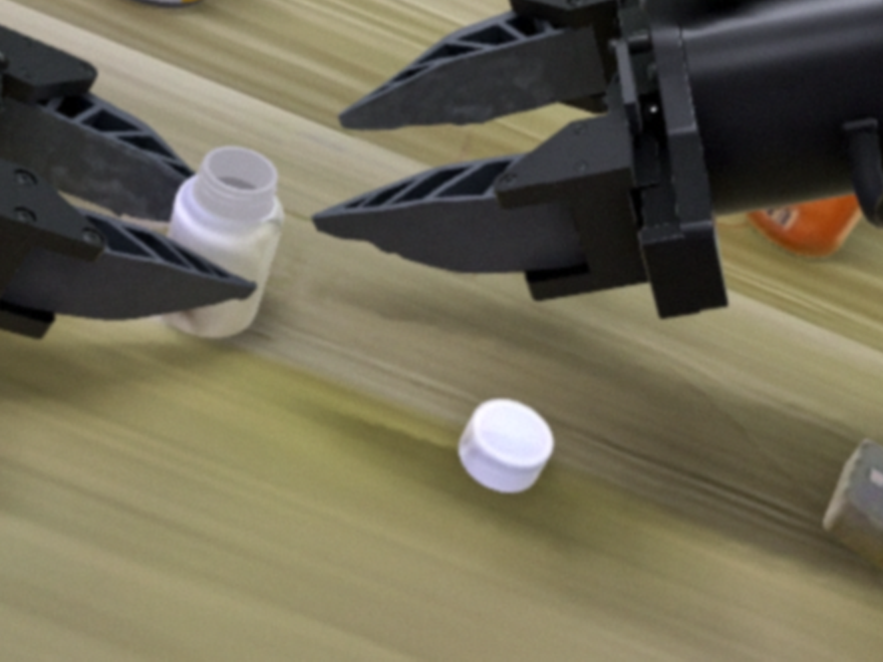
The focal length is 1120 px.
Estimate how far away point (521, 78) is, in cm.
33.0
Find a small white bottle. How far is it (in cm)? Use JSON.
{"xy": [224, 232], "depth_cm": 32.8}
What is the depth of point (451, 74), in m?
0.328
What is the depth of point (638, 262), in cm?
27.2
